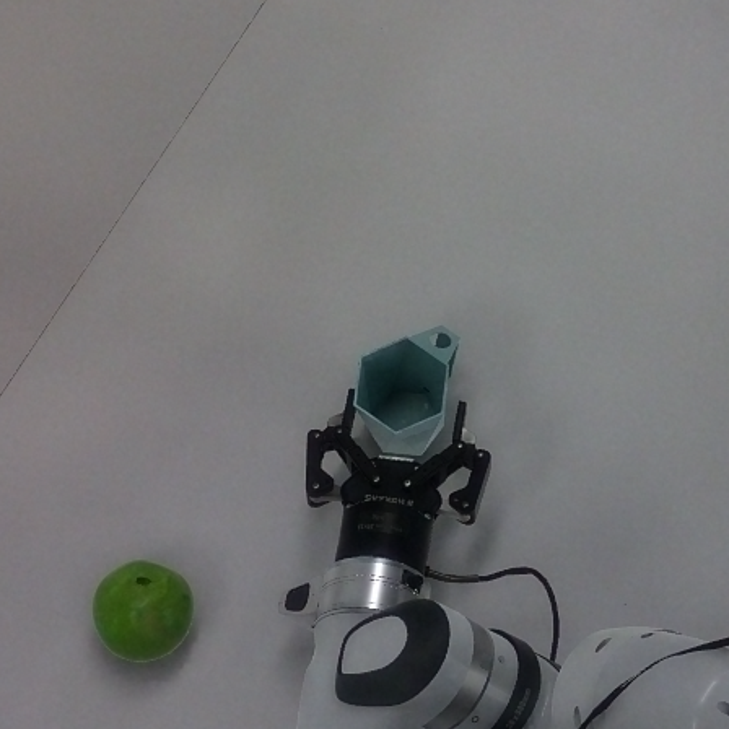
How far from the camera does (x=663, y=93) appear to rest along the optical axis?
266.4cm

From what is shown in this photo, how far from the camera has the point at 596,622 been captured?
2.512 meters

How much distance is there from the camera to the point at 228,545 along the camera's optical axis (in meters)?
2.549

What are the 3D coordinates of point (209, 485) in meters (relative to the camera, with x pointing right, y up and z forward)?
(-0.133, -0.104, 2.567)

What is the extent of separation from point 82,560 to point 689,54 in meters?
0.705

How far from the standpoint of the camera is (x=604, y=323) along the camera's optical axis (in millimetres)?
2597

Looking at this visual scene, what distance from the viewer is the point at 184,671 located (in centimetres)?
251.6

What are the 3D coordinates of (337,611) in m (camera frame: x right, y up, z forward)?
(-0.021, -0.196, 2.378)

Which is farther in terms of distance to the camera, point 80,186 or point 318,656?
point 80,186

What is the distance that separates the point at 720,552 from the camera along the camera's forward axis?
8.289 feet

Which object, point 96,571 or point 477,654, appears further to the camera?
point 96,571

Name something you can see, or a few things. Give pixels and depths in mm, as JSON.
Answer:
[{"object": "green fruit", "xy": [145, 602], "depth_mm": 2455}, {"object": "light blue mug", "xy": [415, 407], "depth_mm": 2575}]

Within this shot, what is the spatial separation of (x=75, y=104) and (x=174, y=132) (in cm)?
9.5

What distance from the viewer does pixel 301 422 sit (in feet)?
8.468

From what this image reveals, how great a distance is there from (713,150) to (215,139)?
1.459ft

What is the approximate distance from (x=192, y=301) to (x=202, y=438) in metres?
0.126

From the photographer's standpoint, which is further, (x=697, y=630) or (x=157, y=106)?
(x=157, y=106)

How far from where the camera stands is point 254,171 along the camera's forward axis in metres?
2.658
